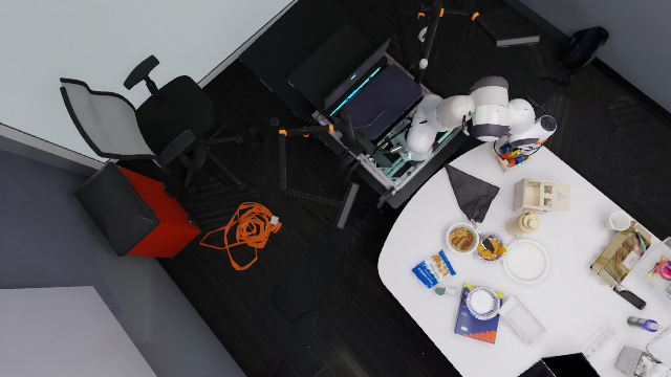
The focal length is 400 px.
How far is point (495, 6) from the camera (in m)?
3.022
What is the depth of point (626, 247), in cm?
185.1
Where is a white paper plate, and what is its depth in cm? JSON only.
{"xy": [524, 270], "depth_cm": 194.6}
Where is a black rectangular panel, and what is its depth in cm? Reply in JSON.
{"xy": [339, 65], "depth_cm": 198.9}
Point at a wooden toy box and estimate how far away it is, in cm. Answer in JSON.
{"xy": [532, 192], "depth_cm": 200.0}
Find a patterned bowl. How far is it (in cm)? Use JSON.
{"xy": [482, 305], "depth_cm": 189.2}
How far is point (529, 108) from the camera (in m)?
1.345
